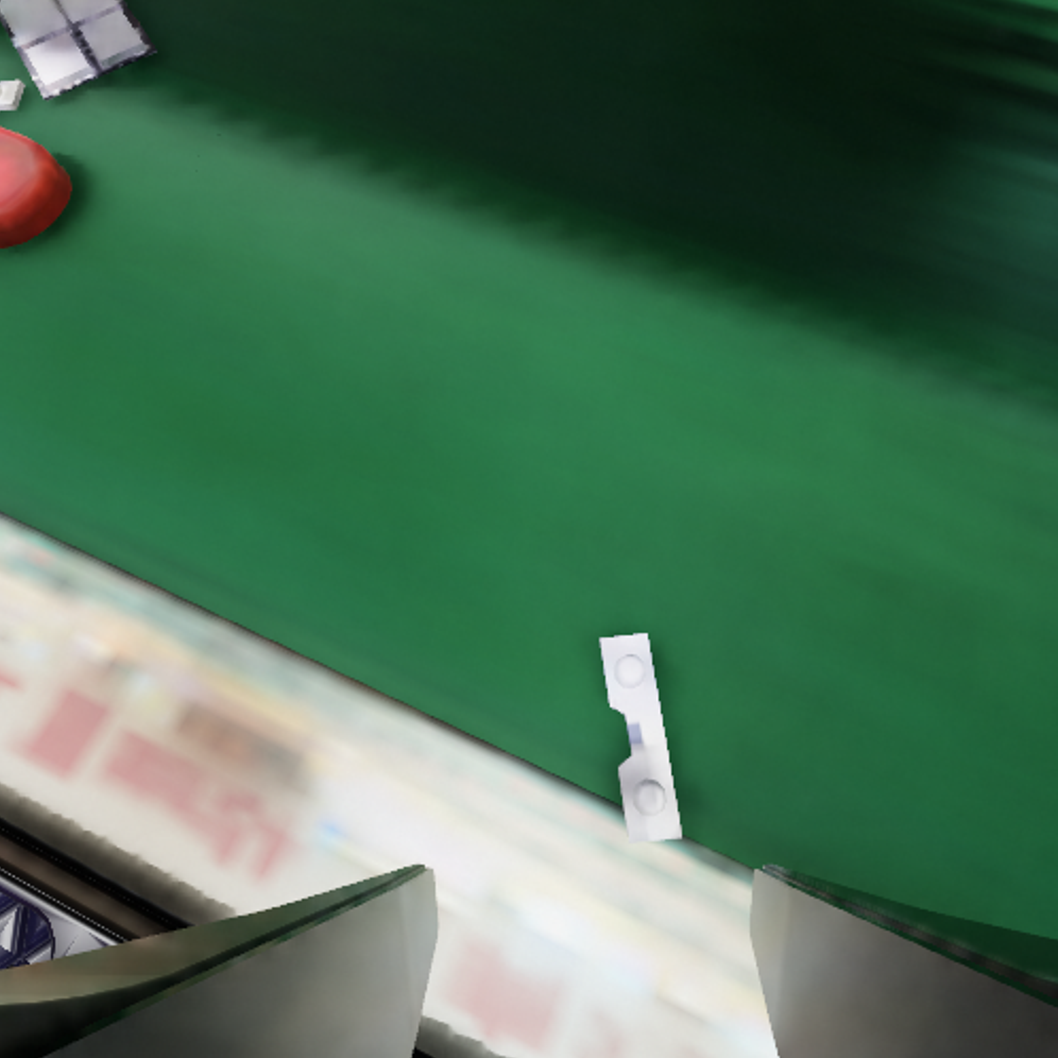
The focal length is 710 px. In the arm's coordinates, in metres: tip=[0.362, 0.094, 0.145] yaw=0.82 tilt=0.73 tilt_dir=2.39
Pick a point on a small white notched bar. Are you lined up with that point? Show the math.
Small white notched bar: at (625, 680)
Going straight down, the gripper lands at: (593, 856)
Gap right in the picture ≈ 0.008 m
Gap up in the picture ≈ 0.033 m
Picture right, in the arm's axes = (cos(yaw), sin(yaw)) = (cos(0.82), sin(0.82)) = (0.682, 0.731)
Picture up, in the arm's axes = (-sin(yaw), cos(yaw)) = (-0.731, 0.682)
Move = gap right * picture right + gap up * picture up = 0.008 * (0.682, 0.731) + 0.033 * (-0.731, 0.682) = (-0.019, 0.028) m
Goal = tip + move = (0.362, 0.094) + (-0.019, 0.028) = (0.343, 0.122) m
Length of the move = sqrt((-0.019)^2 + 0.028^2) = 0.034 m
Lined up (within 0.02 m)? 0.034 >= 0.02, so no
